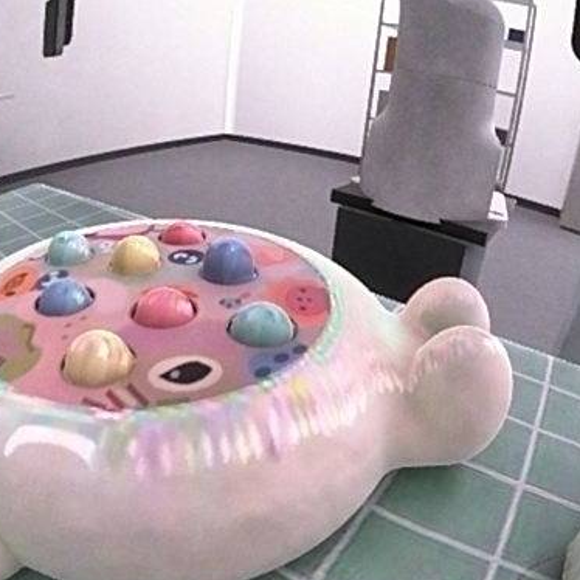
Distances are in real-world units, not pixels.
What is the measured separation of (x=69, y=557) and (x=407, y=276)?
0.396m

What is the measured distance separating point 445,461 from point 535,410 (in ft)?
0.261

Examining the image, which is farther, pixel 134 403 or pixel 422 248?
pixel 422 248

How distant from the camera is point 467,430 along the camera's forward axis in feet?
0.414

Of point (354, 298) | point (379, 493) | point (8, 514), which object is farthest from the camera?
point (354, 298)

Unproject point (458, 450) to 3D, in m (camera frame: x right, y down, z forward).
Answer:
(0.054, 0.052, 0.131)

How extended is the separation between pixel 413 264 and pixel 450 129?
13.7 centimetres

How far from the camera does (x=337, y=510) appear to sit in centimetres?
11.7

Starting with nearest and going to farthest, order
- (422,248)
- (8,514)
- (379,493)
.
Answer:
(8,514) < (379,493) < (422,248)

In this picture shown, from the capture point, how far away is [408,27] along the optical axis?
366mm

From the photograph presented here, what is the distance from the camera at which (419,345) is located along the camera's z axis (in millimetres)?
153

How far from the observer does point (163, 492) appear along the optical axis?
0.305 feet

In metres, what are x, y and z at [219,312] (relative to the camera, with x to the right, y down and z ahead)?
(-0.024, 0.008, 0.151)

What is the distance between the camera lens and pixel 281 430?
0.110 meters

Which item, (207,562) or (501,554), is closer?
(207,562)

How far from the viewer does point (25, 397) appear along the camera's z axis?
0.340 ft

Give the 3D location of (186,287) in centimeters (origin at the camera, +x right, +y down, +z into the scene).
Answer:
(-3.9, -0.1, 16.6)

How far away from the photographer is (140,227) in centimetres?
22.1

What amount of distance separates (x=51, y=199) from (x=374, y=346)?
0.408 metres

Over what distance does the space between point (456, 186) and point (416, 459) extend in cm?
32.6

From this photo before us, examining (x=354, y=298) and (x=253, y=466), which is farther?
(x=354, y=298)

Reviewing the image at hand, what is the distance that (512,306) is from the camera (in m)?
1.776

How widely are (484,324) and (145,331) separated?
12.3 cm
